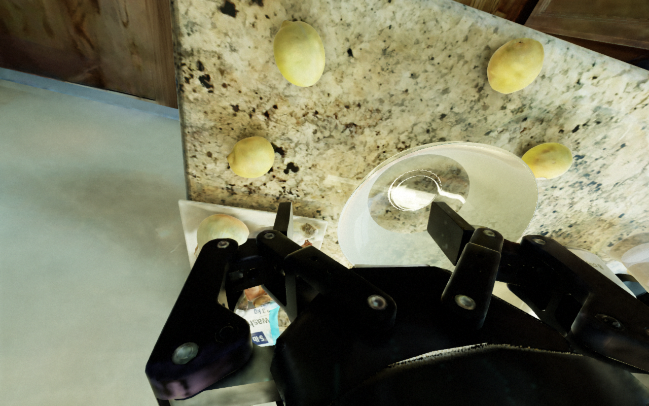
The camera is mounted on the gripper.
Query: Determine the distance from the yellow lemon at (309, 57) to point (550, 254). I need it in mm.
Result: 287 mm
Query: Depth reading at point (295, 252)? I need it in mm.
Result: 94 mm
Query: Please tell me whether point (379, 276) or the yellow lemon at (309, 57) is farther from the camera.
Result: the yellow lemon at (309, 57)
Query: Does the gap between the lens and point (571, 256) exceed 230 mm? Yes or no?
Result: no
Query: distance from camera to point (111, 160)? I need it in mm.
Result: 911 mm
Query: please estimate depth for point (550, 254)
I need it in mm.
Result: 102 mm
